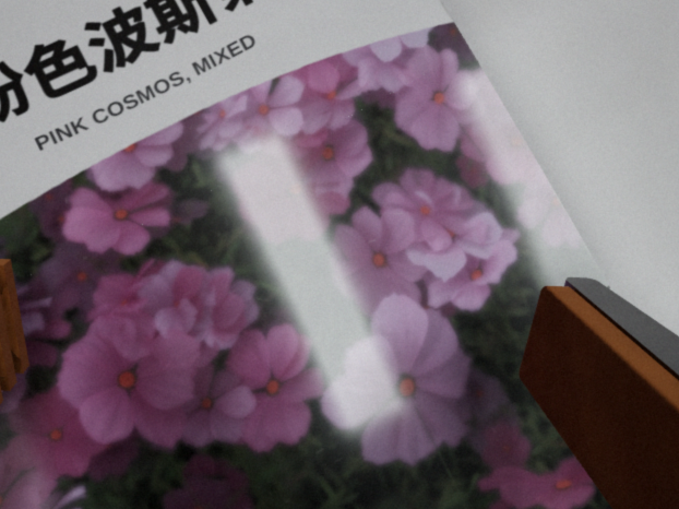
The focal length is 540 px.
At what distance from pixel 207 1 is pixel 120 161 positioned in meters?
0.03

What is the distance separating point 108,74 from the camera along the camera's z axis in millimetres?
93

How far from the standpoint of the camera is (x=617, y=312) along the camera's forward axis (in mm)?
66

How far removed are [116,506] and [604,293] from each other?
76mm

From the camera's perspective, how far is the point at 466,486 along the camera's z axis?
0.09 metres

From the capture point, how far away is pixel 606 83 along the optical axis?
0.360 feet

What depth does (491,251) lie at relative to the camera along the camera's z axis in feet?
0.31

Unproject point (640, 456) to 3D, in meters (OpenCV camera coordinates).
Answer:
(0.027, 0.019, 0.054)

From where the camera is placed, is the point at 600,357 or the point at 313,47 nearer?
the point at 600,357

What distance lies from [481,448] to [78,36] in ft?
0.32

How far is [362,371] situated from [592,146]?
2.32 inches

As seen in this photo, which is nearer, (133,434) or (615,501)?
(615,501)

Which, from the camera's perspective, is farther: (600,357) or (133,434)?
(133,434)

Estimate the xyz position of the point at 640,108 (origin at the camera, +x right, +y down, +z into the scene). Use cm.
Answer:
(5.3, -2.6, 11.0)

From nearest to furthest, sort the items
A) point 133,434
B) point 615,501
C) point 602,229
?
point 615,501 < point 133,434 < point 602,229

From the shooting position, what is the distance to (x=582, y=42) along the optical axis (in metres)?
0.11

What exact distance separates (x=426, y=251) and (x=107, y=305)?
0.05m

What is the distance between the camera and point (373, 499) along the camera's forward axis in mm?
85

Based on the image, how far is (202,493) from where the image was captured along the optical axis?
0.08 meters

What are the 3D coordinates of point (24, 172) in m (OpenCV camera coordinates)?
(-0.054, -0.014, 0.087)

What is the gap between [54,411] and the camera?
0.265ft

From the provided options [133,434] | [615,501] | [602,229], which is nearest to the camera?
[615,501]
